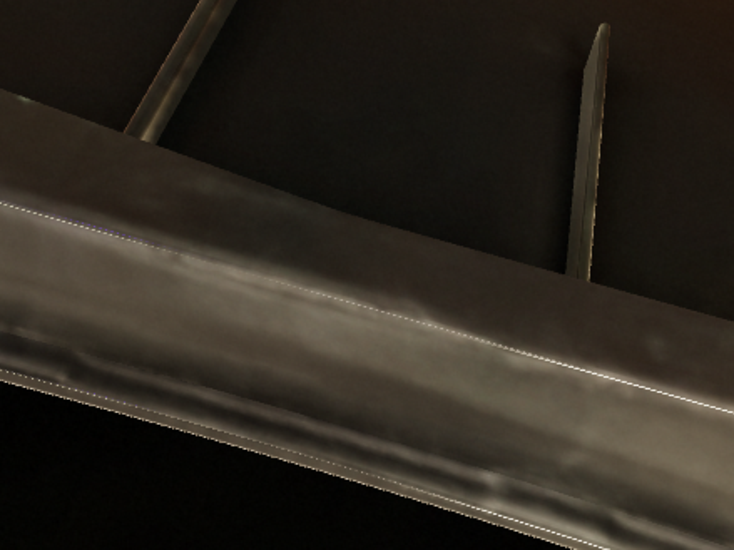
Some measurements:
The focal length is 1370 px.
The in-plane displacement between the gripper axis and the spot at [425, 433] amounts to 0.03 m to the right and 0.11 m down.
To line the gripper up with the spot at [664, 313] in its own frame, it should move 0.08 m to the right and 0.09 m down.
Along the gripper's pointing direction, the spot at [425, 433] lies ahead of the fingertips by 0.13 m.
